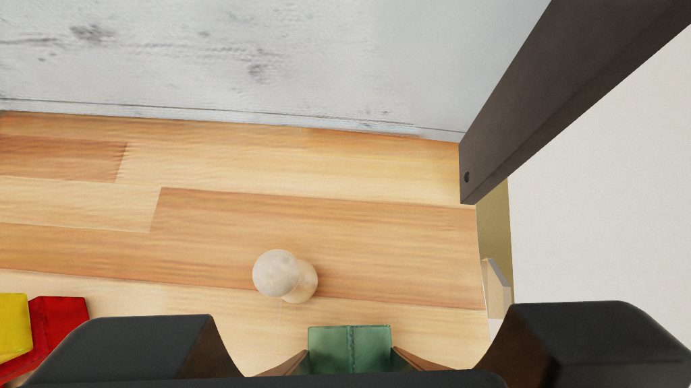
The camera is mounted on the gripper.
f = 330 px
How far is the plain wooden toy at (289, 270) located from pixel (596, 330)?
(A) 107 mm
(B) 67 mm
(A) 107 mm
What's the distance from my viewpoint to the plain wooden toy at (289, 270)?
(A) 134 mm
(B) 294 mm
(C) 61 mm
(D) 28 mm
(A) 134 mm
Depth reading at pixel (0, 203)?
(A) 210 mm
(B) 128 mm
(A) 210 mm
Pixel (596, 330) nearer to the lens than pixel (154, 203)?
(A) Yes
(B) No
(A) Yes
what is distance of pixel (304, 188) to the camera
(A) 439 mm
(B) 207 mm
(B) 207 mm
Pixel (311, 184) or pixel (492, 174), farther from camera?
(A) pixel (492, 174)
(B) pixel (311, 184)
(B) pixel (311, 184)
How far away does pixel (20, 281) sit from the point where this was shot?
(A) 108 mm
(B) 194 mm
(B) 194 mm
